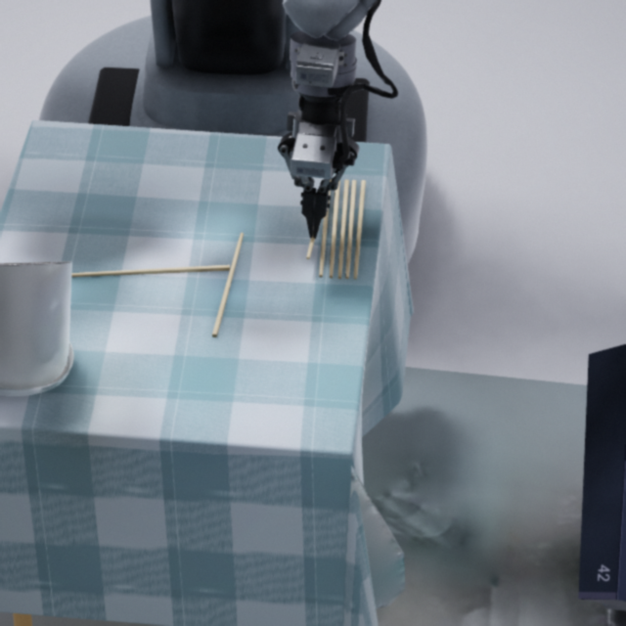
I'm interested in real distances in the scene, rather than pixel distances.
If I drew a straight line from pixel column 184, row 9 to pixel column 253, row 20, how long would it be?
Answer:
Pixel column 184, row 9 and pixel column 253, row 20 are 0.09 m apart.
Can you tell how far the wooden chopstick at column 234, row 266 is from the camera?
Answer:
The camera sees the wooden chopstick at column 234, row 266 at a depth of 2.76 m.
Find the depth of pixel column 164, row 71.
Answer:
Relative to the camera, pixel column 164, row 71 sits at a depth of 3.28 m.
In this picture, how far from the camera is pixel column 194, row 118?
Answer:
Pixel column 194, row 118 lies at roughly 3.27 m from the camera.
